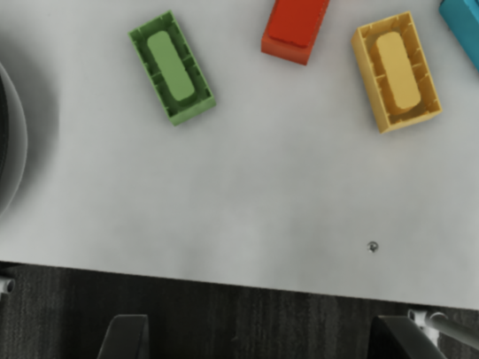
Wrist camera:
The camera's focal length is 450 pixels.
[request] Should the TCP slide left or right to align with the yellow toy brick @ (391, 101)?
[reply] right
[request] Give me the side offset to the green toy block @ (160, 44), measured from the fingertips. Give it in centimeters. Count right as positive.
[reply] -3.8
[request] Would a 40 cm advance of the TCP along its approach vector fall short of the green toy block @ (160, 44)?
[reply] no
[request] Along the gripper's forward direction, how far do the fingertips have left to the surface at (441, 271) in centimeters?
[reply] 17.7
[request] Give the horizontal offset in the image from the fingertips to the red toy block @ (295, 18). Give it in centimeters. Positive means right.
[reply] +4.5
